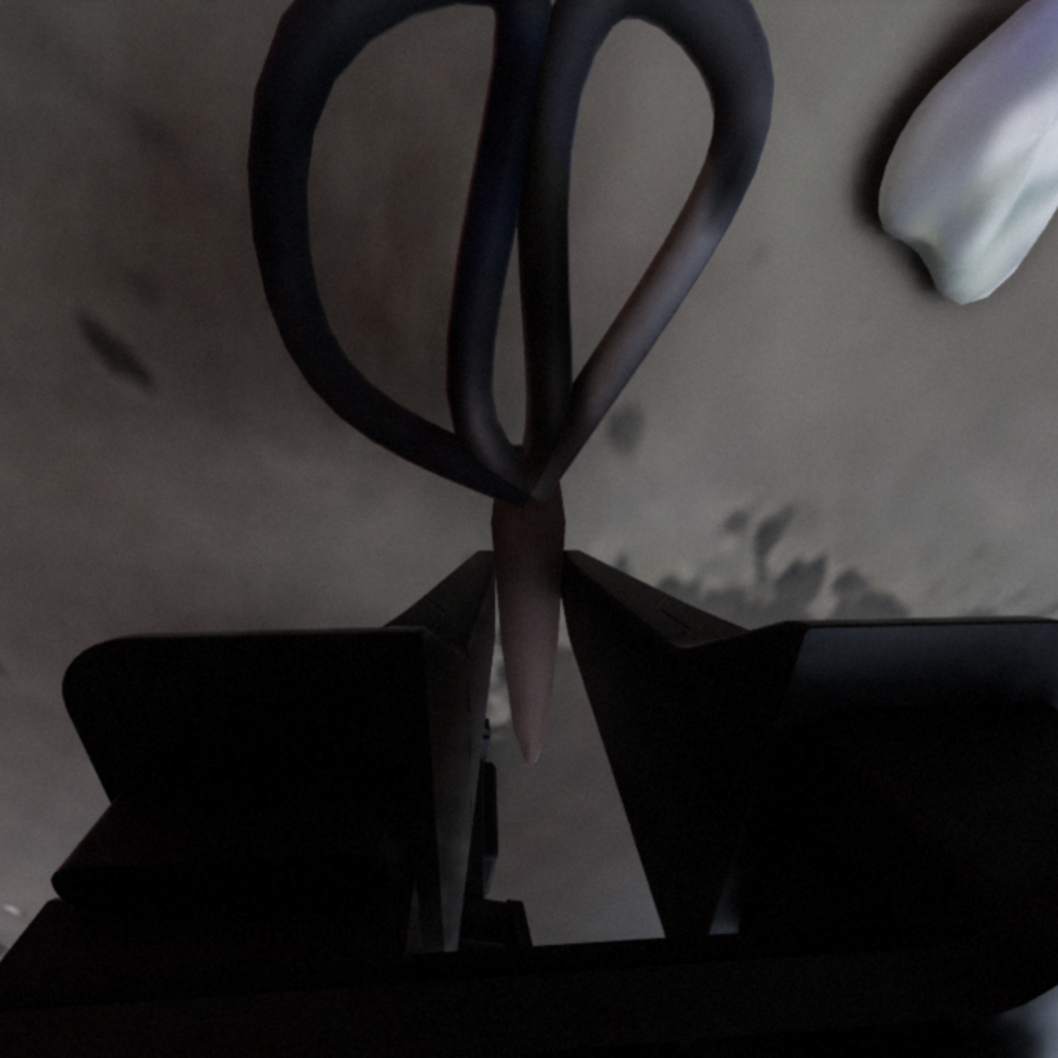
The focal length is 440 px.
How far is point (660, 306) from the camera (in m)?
0.085
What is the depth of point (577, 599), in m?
0.093
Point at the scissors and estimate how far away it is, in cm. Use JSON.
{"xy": [567, 36], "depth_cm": 7.1}
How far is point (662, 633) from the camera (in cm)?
6.2
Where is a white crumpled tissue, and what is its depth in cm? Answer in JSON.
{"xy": [1004, 95], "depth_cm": 11.4}
